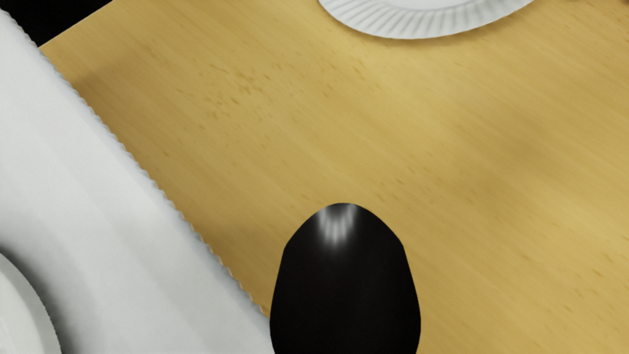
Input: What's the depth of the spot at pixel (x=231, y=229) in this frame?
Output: The depth is 426 millimetres.
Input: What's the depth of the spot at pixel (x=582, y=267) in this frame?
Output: The depth is 409 millimetres.
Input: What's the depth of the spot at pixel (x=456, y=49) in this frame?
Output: The depth is 503 millimetres.
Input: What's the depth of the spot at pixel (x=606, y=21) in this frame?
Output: The depth is 515 millimetres.
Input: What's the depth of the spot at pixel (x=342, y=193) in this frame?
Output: The depth is 439 millimetres.
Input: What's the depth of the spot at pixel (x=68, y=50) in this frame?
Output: The depth is 509 millimetres.
